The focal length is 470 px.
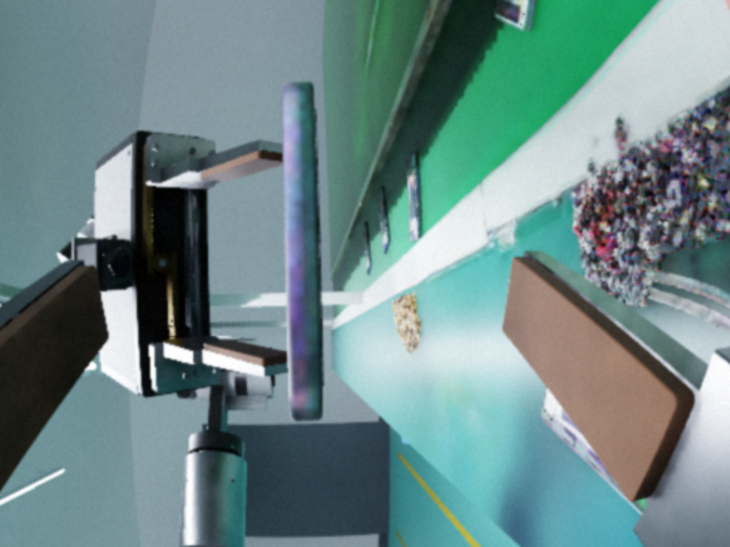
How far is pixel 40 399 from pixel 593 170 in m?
0.32

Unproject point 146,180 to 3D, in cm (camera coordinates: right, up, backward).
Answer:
(-10.7, 4.7, -21.2)

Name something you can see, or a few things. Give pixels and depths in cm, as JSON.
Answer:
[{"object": "smartphone", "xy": [298, 345], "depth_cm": 9.7}]

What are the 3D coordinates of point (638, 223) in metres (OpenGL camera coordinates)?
(0.158, 0.029, -0.239)

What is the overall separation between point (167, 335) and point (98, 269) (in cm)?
5.7

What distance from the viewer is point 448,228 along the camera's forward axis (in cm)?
61.2

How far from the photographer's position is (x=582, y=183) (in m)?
0.30

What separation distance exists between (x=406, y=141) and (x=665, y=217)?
772 mm

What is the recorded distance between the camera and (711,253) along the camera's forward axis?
7.30 inches

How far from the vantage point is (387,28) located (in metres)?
0.98

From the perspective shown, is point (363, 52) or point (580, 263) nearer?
point (580, 263)

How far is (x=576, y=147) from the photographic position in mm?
301

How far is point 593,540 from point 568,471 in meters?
0.06

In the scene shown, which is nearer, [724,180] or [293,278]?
[293,278]

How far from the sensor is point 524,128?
430 millimetres

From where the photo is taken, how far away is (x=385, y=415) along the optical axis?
43.76 inches

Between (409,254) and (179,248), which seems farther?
(409,254)

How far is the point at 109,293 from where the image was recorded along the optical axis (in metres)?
0.25
